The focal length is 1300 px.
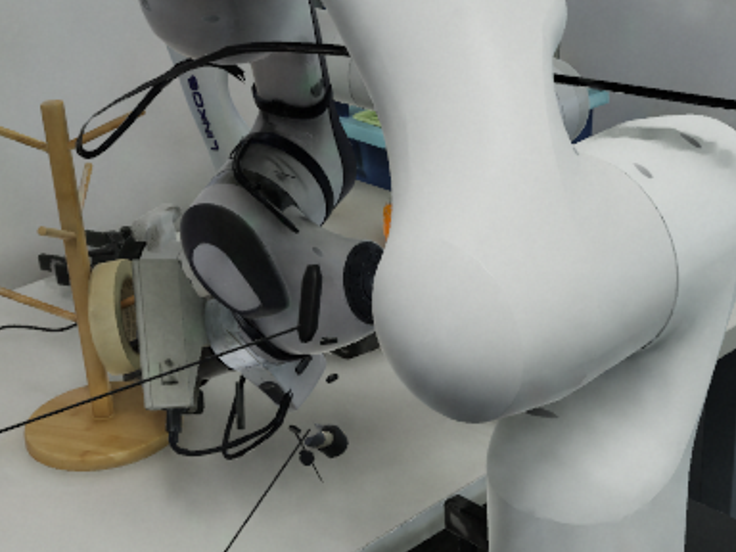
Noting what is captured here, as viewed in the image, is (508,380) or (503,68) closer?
(508,380)

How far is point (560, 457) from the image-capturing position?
2.204 feet

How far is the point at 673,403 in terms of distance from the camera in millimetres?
668

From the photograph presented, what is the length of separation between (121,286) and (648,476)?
0.730 metres

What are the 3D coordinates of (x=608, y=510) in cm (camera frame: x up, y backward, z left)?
(-12.0, -65.9, -12.3)

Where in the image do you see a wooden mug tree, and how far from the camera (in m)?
(62, 181), 1.237 m

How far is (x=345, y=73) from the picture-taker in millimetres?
1345

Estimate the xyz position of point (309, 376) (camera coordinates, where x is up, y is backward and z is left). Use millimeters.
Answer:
(-92, -1185, 53)

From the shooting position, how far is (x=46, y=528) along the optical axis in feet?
3.912

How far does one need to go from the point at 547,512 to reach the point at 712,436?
144.3 centimetres

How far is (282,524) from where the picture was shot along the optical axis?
117.5 cm

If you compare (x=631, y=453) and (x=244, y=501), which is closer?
(x=631, y=453)

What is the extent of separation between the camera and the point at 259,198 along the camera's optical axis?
1027 mm

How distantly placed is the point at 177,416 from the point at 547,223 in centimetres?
60.2

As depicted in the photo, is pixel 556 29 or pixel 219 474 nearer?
pixel 556 29

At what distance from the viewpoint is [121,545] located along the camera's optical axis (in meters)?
1.160

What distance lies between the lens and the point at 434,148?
607 mm

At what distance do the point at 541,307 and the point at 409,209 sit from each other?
0.082 m
